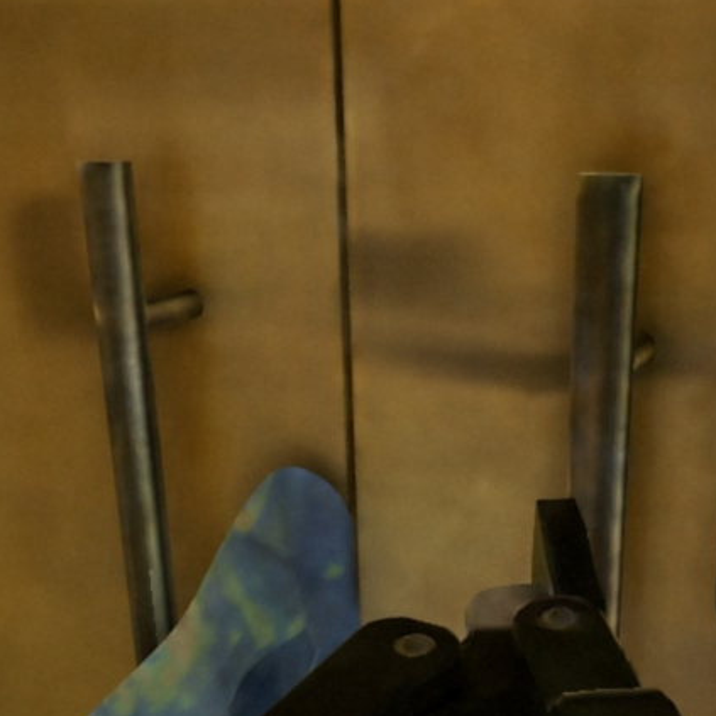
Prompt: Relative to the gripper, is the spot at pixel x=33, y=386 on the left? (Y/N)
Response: Y

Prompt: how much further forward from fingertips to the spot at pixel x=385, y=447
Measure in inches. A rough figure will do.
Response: 3

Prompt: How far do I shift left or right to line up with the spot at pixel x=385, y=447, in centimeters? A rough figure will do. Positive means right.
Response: -5

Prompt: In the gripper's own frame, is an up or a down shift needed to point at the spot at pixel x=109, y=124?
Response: up

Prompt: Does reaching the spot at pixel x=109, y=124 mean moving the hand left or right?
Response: left

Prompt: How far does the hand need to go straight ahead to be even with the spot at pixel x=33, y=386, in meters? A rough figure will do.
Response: 0.13

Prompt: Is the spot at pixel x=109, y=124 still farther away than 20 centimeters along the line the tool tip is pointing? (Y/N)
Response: N

